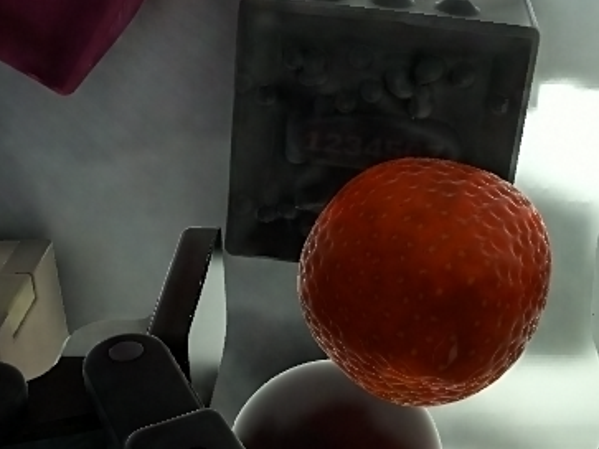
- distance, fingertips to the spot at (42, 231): 12 cm.
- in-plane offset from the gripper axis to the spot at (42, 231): Left 9 cm, down 3 cm.
